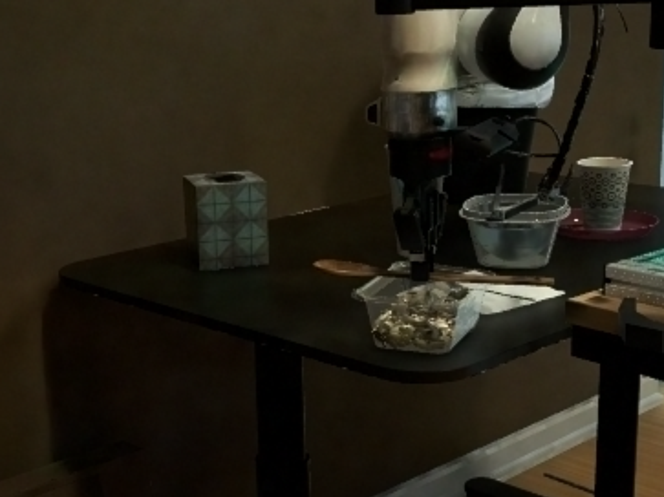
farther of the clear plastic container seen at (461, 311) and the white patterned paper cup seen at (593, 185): the white patterned paper cup
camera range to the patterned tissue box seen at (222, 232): 1.81 meters
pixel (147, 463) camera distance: 2.08 meters
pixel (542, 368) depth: 2.92 meters
